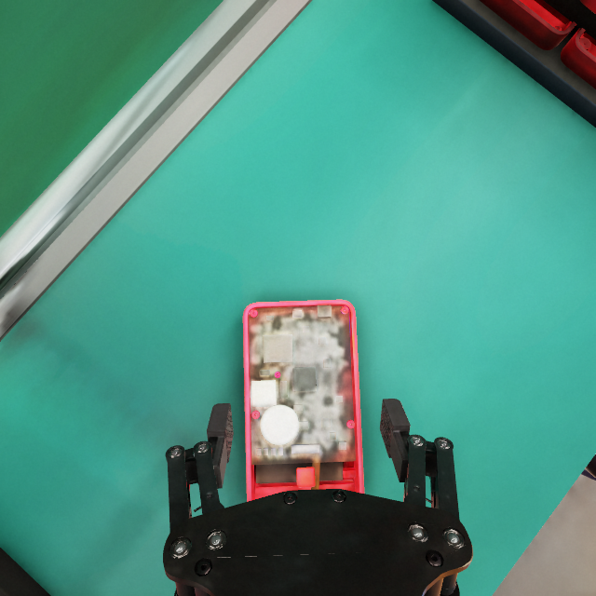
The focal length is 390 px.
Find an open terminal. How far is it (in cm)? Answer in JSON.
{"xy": [282, 345], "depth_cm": 21.4}
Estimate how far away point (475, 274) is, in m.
0.23
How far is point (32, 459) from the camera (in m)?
0.22
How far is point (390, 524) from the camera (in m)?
0.12
